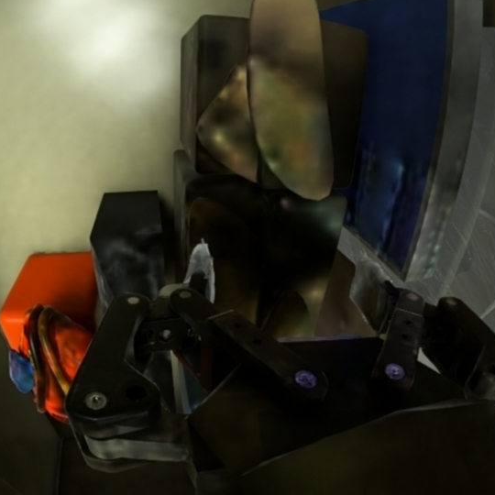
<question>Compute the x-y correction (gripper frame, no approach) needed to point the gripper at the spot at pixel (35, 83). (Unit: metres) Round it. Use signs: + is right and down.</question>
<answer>(-0.17, -0.11)</answer>
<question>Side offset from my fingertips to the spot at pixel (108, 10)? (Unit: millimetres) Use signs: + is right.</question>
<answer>-115</answer>
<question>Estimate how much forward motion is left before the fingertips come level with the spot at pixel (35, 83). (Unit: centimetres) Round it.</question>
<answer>6</answer>
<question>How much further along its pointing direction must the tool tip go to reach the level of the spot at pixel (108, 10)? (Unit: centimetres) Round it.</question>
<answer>6</answer>
